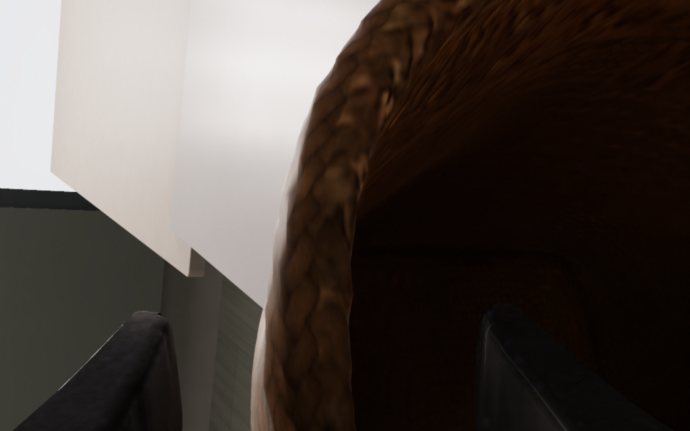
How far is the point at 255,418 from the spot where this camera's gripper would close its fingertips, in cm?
6.9

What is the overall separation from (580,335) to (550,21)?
0.759ft

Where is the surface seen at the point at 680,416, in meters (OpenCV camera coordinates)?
(0.148, 0.089, 0.354)

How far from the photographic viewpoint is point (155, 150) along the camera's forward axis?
1187mm

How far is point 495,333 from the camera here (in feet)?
0.35

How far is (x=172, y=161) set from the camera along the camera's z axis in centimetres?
110.9

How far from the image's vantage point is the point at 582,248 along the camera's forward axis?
39.4 cm

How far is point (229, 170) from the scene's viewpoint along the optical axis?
87.7cm

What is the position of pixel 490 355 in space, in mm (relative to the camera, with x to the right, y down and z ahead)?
(20, 19, 109)

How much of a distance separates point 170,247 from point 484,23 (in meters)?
0.97

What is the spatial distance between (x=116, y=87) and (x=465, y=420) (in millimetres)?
1211

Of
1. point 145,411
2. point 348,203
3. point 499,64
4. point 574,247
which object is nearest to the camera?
point 145,411

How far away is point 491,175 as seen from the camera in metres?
0.34

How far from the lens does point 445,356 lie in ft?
1.22

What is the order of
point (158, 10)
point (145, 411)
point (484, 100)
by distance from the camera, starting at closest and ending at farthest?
point (145, 411) → point (484, 100) → point (158, 10)

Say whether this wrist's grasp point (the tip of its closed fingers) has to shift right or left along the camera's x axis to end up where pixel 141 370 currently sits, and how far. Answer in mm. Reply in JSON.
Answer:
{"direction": "left", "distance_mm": 23}

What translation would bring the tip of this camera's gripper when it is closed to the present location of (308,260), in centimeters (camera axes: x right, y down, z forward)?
(-0.3, -1.6, -0.3)

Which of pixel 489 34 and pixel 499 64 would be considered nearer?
pixel 489 34

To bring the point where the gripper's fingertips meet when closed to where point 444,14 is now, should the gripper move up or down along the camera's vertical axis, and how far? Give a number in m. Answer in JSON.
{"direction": "up", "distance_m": 0.058}

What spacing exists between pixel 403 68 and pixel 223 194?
77.0 centimetres

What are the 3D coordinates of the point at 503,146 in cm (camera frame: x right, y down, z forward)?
(6.1, -2.6, 30.7)

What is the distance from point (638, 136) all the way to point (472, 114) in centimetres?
9.9

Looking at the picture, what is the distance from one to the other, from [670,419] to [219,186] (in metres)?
0.63

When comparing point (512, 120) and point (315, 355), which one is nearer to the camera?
point (315, 355)

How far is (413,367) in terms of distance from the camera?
0.36 m

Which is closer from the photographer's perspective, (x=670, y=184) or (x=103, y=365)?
(x=103, y=365)

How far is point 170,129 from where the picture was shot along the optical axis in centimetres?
112.6
